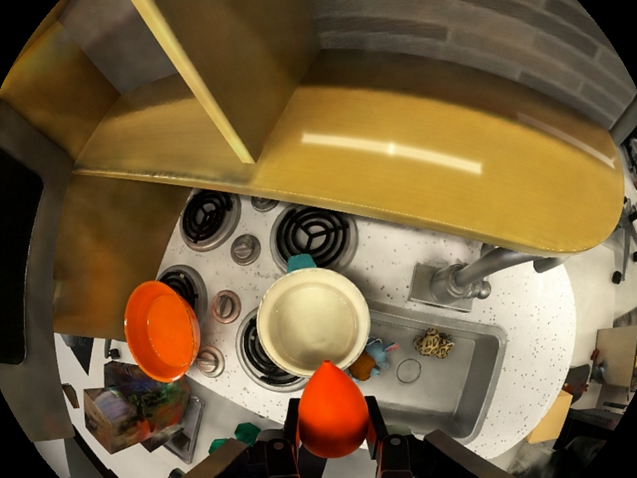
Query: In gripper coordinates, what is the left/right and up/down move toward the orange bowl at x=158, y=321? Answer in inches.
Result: You'd move 11.1 in left and 1.4 in down.
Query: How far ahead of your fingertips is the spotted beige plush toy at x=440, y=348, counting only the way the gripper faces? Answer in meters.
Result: 0.185 m in the pointing direction.
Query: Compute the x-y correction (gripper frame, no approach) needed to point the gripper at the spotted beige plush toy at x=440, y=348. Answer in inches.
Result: The gripper should go 6.9 in right and 2.3 in down.
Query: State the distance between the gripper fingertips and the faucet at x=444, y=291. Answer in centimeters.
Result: 18.8 cm.
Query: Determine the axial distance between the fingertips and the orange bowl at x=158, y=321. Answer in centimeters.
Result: Approx. 21.4 cm.
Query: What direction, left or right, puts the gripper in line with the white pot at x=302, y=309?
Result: Should be left.
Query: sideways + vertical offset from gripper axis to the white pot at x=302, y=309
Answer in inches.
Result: It's 1.2 in left and 0.5 in up.
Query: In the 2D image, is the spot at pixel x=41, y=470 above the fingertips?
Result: No.
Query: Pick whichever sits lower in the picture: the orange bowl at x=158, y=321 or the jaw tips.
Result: The jaw tips are lower in the picture.
